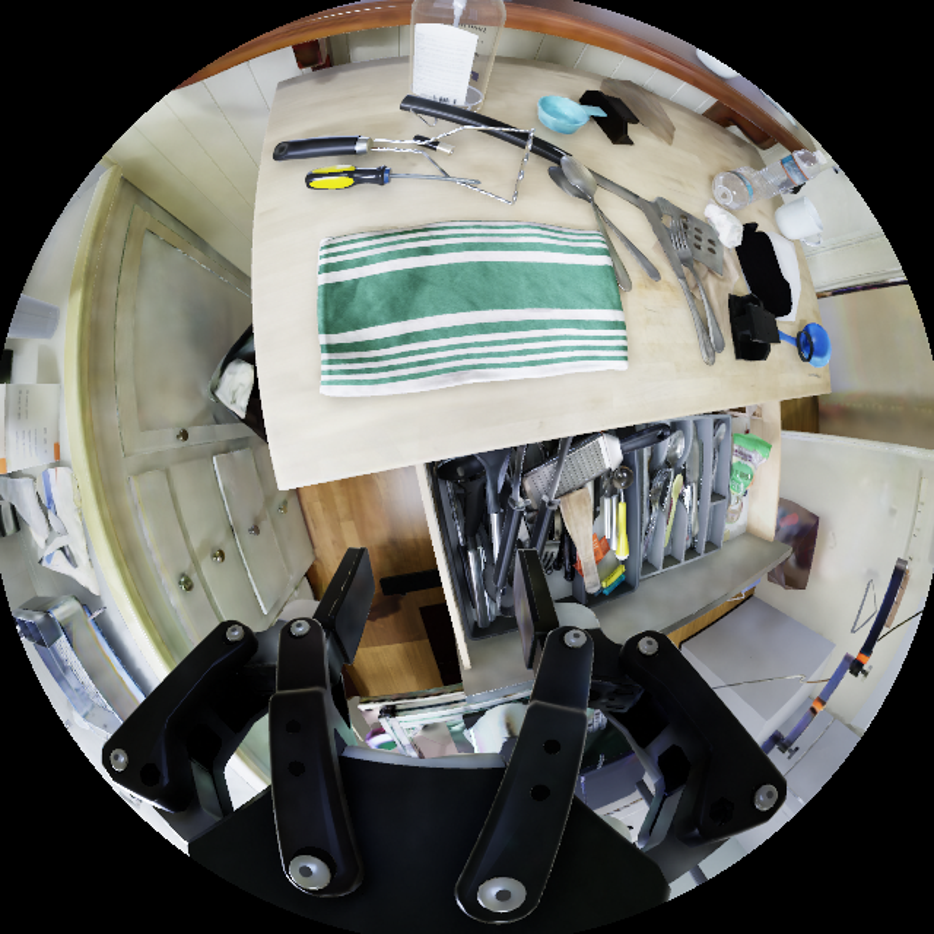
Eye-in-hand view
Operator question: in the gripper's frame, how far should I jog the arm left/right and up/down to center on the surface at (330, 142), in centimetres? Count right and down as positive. [-14.4, -33.8]
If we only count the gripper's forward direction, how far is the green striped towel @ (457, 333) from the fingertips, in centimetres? 22.5
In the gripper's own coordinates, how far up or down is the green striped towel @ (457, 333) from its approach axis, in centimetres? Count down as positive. -8.8
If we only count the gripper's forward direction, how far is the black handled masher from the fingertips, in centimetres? 23.7
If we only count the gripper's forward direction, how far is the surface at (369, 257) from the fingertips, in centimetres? 23.0
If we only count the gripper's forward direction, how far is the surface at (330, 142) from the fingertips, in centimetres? 23.7
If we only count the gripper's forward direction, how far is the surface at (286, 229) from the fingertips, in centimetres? 23.6
